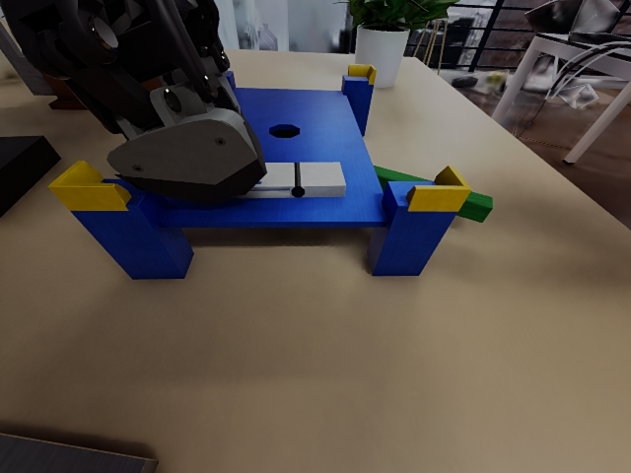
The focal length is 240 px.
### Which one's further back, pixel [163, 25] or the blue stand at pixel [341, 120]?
The blue stand at pixel [341, 120].

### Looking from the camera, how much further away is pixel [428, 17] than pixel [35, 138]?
160 mm.

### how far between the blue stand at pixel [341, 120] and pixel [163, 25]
187 mm.

